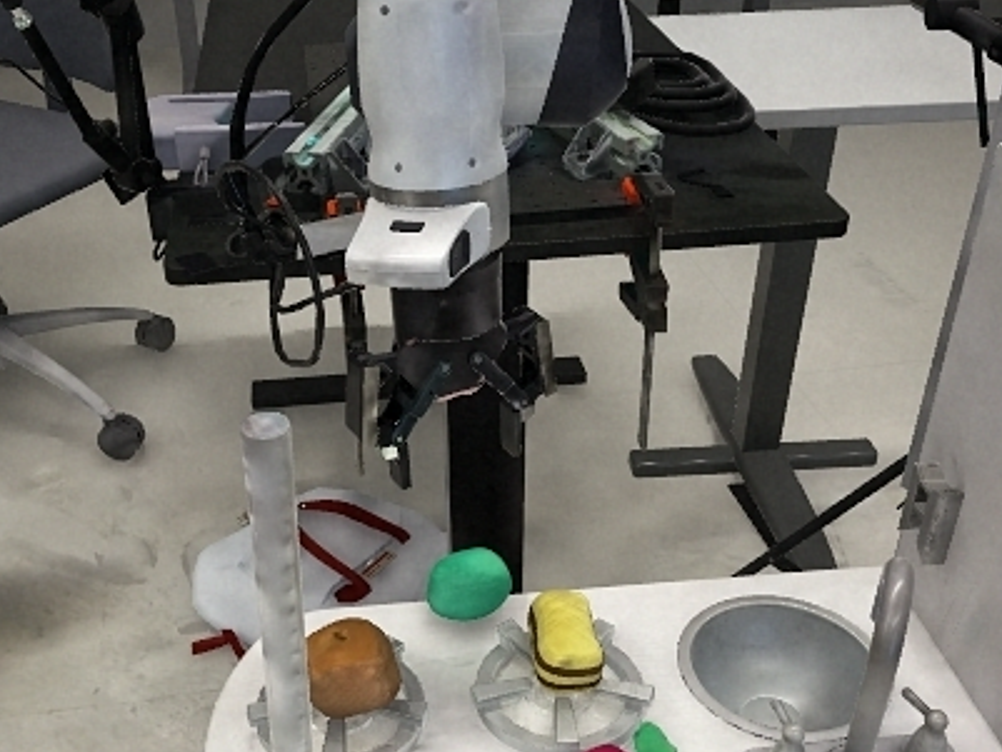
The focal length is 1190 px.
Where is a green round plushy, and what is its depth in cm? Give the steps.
Pixel: (488, 585)
Edges: (427, 584), (511, 584)
Apparent size = 511 - 427 = 84 px
Real size: about 6.9 cm
Depth = focal length * real size / apparent size = 1190 * 6.9 / 84 = 97.8 cm
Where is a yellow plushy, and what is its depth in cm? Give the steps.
Pixel: (560, 635)
Edges: (532, 645), (597, 636)
Apparent size = sqrt((597 - 532)^2 + (645 - 636)^2) = 66 px
Real size: about 4.9 cm
Depth = focal length * real size / apparent size = 1190 * 4.9 / 66 = 88.3 cm
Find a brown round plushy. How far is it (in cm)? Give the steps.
Pixel: (343, 673)
Edges: (338, 620), (362, 714)
Apparent size = sqrt((362 - 338)^2 + (714 - 620)^2) = 97 px
Real size: about 7.2 cm
Depth = focal length * real size / apparent size = 1190 * 7.2 / 97 = 88.3 cm
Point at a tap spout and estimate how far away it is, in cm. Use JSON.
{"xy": [885, 610], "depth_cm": 76.7}
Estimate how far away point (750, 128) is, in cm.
122.3
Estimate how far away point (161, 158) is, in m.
1.17
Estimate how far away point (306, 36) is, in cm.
157.9
